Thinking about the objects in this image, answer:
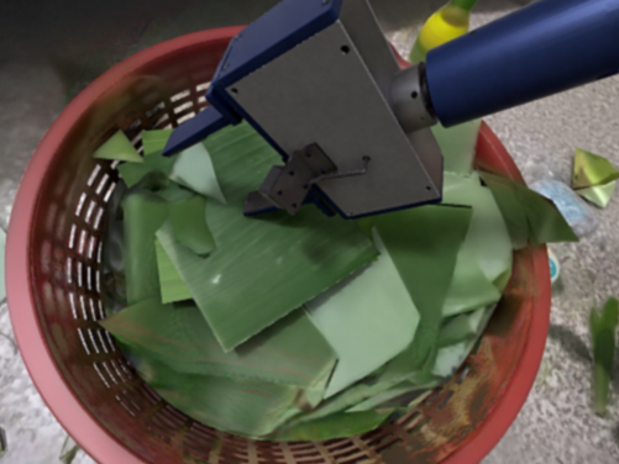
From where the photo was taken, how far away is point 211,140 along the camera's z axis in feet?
1.265

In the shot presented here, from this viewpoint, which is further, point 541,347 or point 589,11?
point 541,347

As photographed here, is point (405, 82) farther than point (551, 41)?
Yes

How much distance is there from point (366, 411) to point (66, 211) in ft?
1.025

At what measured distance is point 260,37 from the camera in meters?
0.194

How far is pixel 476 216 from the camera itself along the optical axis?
362 mm

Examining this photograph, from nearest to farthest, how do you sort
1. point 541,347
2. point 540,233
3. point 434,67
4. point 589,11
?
point 589,11, point 434,67, point 541,347, point 540,233

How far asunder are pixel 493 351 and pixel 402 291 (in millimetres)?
92

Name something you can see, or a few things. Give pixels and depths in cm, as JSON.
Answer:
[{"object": "long leaf scrap", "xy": [601, 338], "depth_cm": 54.7}, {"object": "red plastic basket", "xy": [131, 88], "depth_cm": 34.4}, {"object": "green banana leaf", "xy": [168, 270], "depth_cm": 31.5}, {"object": "yellowish leaf scrap", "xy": [586, 174], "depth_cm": 67.8}]

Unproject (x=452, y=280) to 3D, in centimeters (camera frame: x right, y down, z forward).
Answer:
(13.7, 4.8, 33.5)

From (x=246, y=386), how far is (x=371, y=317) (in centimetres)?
13.7

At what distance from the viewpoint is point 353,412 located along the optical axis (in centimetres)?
30.2

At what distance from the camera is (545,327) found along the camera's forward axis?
29.2cm

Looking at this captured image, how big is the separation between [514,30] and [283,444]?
34.2 centimetres

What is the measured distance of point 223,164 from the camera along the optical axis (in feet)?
1.230

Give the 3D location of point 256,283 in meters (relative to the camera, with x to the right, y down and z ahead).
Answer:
(-0.050, 0.049, 0.323)

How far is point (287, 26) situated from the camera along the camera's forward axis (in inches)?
7.00

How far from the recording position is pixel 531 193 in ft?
1.135
